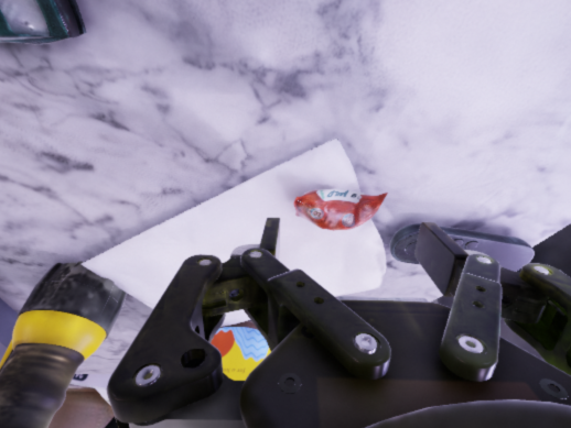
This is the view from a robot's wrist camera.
Prompt: How do the spot at pixel (327, 344) and the sachet at pixel (324, 208) compare, which is closer to the camera? Tell me briefly.
Response: The spot at pixel (327, 344), it seems.

Prompt: Which of the two, the spot at pixel (513, 67) or the spot at pixel (75, 267), is further from the camera? Tell me briefly.
Response: The spot at pixel (75, 267), it's more distant.

Prompt: From this vantage point, how far off is the spot at pixel (449, 220), in inches? Tell me briefly.
Response: Maybe 8.5 inches.

Prompt: Estimate depth: the spot at pixel (90, 90). Use inches. Tell me briefly.
Response: Around 6.1 inches.

Prompt: What distance is the spot at pixel (370, 136) from the camera at, in inches? Tell me briefly.
Response: Roughly 6.7 inches.

Prompt: How far is the spot at pixel (27, 57) from me, looking through this camera, in inches? Tell me briefly.
Response: Looks like 5.7 inches.

Prompt: If you measured straight from the spot at pixel (449, 220) to the sachet at pixel (324, 208) with a ruler, what would you get, in inches? Tell me briefly.
Response: Approximately 4.1 inches.

